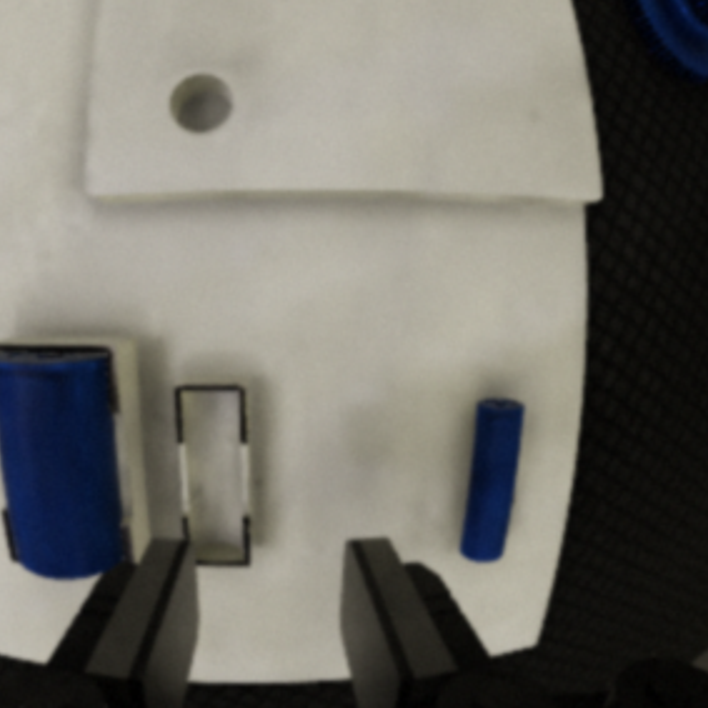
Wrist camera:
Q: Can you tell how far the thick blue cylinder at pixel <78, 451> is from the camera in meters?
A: 0.106m.
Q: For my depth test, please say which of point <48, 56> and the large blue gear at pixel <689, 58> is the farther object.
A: The large blue gear at pixel <689, 58>.
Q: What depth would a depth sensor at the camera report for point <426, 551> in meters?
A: 0.159m.
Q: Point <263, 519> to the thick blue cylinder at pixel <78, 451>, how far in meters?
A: 0.062m.
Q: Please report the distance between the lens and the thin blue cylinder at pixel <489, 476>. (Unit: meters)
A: 0.144m.
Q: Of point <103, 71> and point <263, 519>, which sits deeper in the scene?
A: Point <263, 519>.
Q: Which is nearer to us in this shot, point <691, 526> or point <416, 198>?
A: Point <416, 198>.
